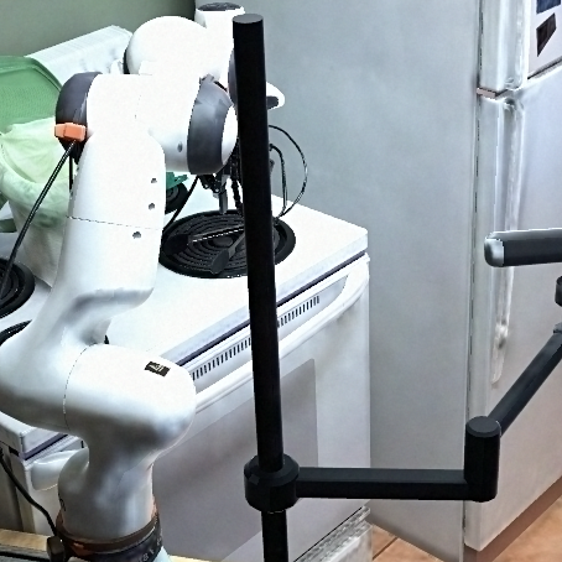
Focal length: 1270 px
Relative to the camera, pixel (107, 219) sits at a depth of 139 centimetres.
The estimated distance from pixel (310, 493) to pixel (178, 458) is 86 centimetres.
Pixel (331, 285) has a depth from the camera of 216 centimetres.
Measured point to point, pixel (331, 285) and pixel (497, 457) are 105 centimetres apart.
The picture puts pixel (497, 457) at a depth of 113 centimetres.
Behind pixel (310, 493), at a greater camera distance, sits pixel (37, 156), by 92 centimetres.
The depth at pixel (178, 458) is 200 centimetres.
